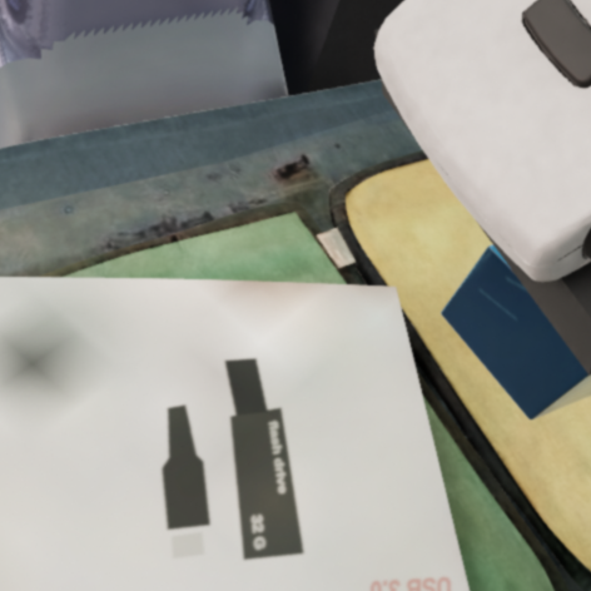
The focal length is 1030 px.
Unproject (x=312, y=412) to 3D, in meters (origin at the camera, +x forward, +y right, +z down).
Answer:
(0.455, 0.008, 0.052)

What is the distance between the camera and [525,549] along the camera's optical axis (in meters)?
0.486

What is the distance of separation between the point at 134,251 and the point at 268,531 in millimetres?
181

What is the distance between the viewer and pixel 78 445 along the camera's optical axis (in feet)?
1.371

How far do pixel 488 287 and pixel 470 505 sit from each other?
19.2 centimetres

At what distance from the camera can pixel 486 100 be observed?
0.654 ft

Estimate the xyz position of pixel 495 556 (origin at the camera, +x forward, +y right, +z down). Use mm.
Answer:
(480, 96, 125)

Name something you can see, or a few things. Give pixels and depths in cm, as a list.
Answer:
- white box [153, 545]: 40.1 cm

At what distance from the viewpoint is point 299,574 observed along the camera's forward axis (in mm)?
409

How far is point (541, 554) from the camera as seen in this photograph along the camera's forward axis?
0.486 meters

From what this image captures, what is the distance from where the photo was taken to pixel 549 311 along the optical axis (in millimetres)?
228

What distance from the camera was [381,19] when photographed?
0.958m

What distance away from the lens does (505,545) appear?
48.5 centimetres

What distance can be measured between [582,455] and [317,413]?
16.4cm
